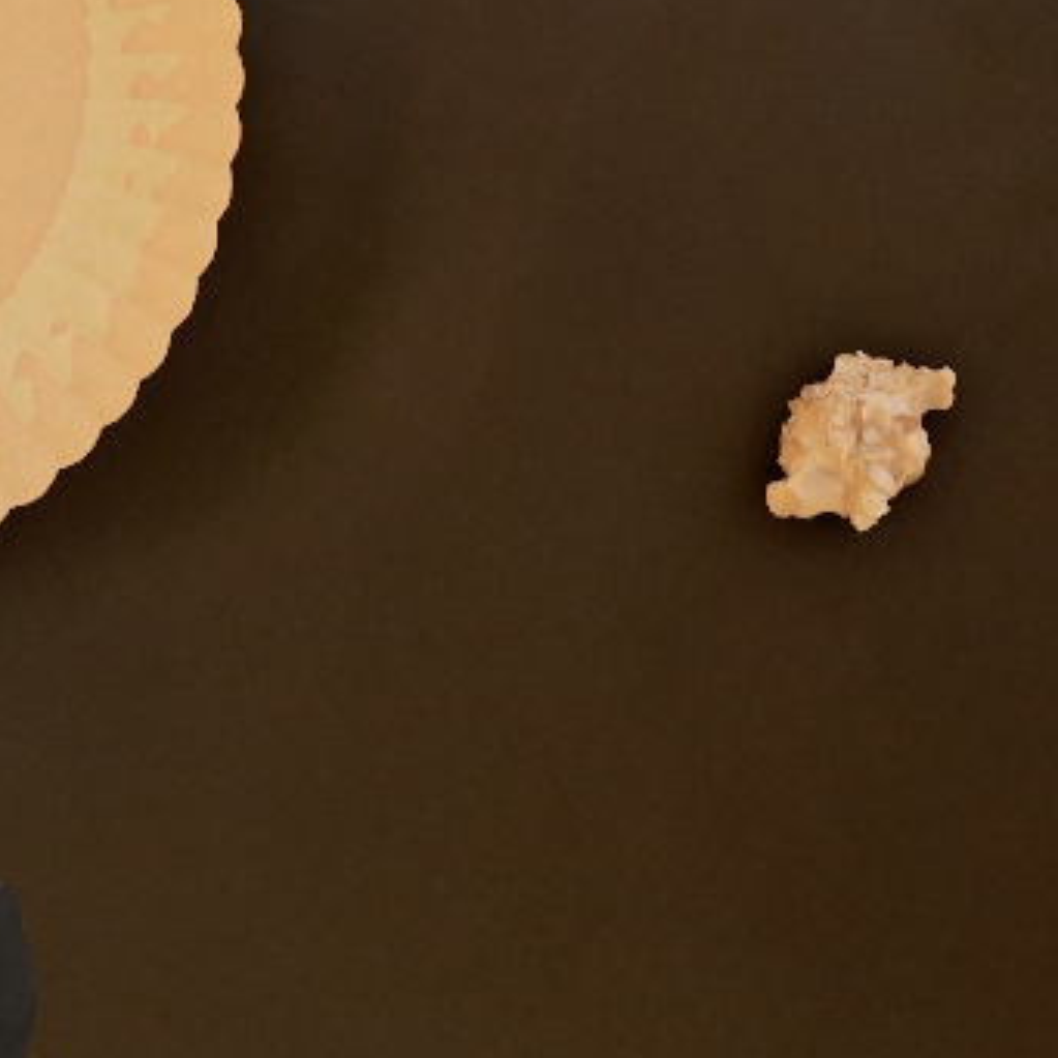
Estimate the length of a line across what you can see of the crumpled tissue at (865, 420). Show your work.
True span ≈ 3.0 cm
Opposite edges: (841, 516), (881, 360)
Span in the image = √((881 − 841)² + (516 − 360)²) = 161 px
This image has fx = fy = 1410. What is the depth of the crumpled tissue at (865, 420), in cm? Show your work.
Depth = focal length × true span ÷ span in the image = 1410 × 3.0 ÷ 161 = 26.3 cm
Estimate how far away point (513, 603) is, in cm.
27.9
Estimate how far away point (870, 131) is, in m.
0.281
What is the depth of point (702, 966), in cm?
27.9
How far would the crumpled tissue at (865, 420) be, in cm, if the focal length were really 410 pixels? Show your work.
Depth = focal length × true span ÷ span in the image = 410 × 3.0 ÷ 161 = 7.6 cm
